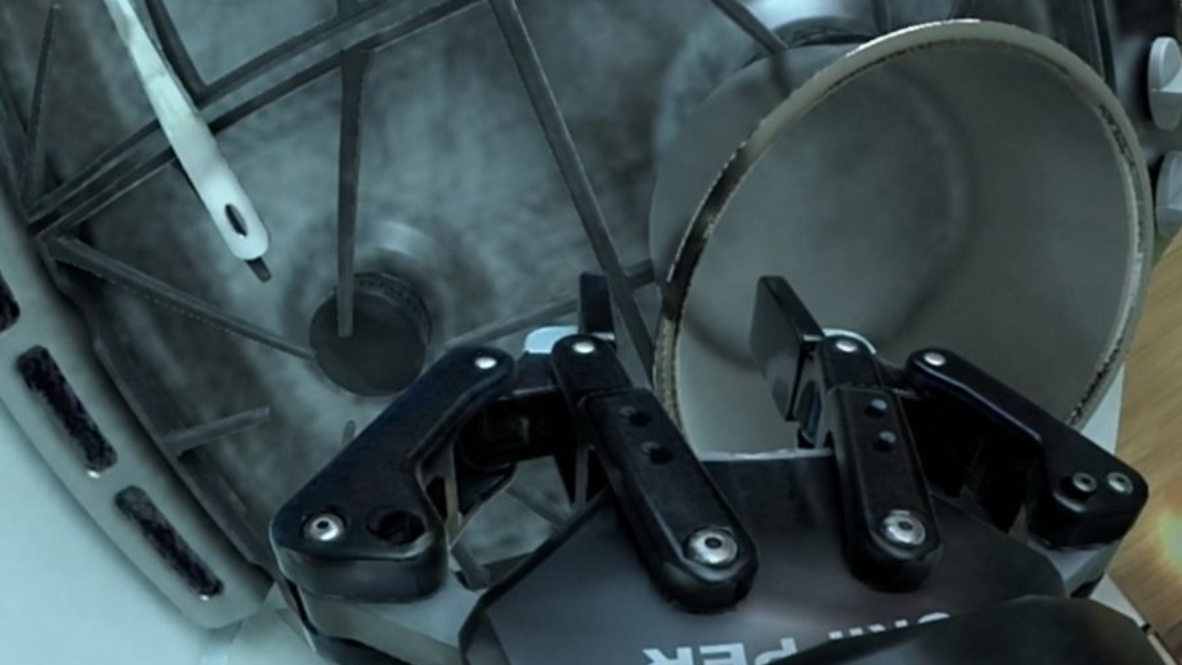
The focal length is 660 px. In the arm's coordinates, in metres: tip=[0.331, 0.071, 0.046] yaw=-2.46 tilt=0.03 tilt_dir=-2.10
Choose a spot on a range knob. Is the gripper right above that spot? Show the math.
Range knob: pixel (1166, 78)
Spot straight below the gripper: (664, 274)
Gap right in the image ≈ 0.290 m
Gap up in the image ≈ 0.086 m
Image right, in the arm's axes = (cos(yaw), sin(yaw)) = (cos(-2.46), sin(-2.46)) = (-0.777, -0.630)
Image up, in the arm's axes = (-sin(yaw), cos(yaw)) = (0.630, -0.777)
Move = gap right × image right + gap up × image up = 0.290 × (-0.777, -0.630) + 0.086 × (0.630, -0.777) = (-0.171, -0.250) m
Target = tip + move = (0.331, 0.071) + (-0.171, -0.250) = (0.160, -0.179) m
Distance to move = √((-0.171)² + (-0.250)²) = 0.303 m
Lined up (within 0.02 m)? 0.303 ≥ 0.02, so no
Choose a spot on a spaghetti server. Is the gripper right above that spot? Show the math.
Spaghetti server: pixel (192, 144)
Spot straight below the gripper: (664, 274)
Gap right in the image ≈ -0.177 m
Gap up in the image ≈ 0.028 m
Image right, in the arm's axes = (cos(yaw), sin(yaw)) = (cos(-2.46), sin(-2.46)) = (-0.777, -0.630)
Image up, in the arm's axes = (-sin(yaw), cos(yaw)) = (0.630, -0.777)
Move = gap right × image right + gap up × image up = -0.177 × (-0.777, -0.630) + 0.028 × (0.630, -0.777) = (0.155, 0.090) m
Target = tip + move = (0.331, 0.071) + (0.155, 0.090) = (0.486, 0.161) m
Distance to move = √(0.155² + 0.090²) = 0.179 m
Lined up (within 0.02 m)? 0.179 ≥ 0.02, so no
